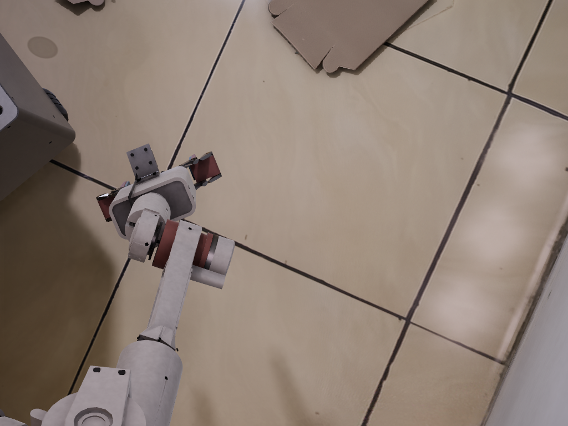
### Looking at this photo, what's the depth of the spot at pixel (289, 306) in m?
1.59 meters.

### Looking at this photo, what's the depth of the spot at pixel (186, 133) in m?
1.63 meters.

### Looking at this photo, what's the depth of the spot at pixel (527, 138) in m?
1.56 meters.

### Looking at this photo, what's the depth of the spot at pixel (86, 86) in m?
1.66 meters.

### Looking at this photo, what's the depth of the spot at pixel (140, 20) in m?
1.65 meters.

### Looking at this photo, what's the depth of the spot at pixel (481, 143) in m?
1.57 meters.

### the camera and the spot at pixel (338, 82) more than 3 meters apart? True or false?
False.

